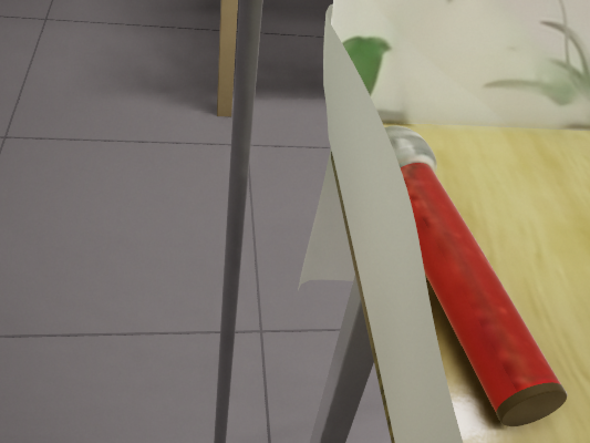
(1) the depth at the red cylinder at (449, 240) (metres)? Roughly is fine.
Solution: 0.4 m
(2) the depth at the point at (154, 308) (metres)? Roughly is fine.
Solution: 1.3 m
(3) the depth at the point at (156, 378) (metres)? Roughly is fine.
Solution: 1.2 m
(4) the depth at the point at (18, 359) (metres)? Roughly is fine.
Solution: 1.2 m
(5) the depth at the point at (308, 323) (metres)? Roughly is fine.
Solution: 1.3 m
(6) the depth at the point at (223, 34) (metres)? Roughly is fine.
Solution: 1.6 m
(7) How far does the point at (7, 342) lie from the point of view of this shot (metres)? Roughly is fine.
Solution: 1.2 m
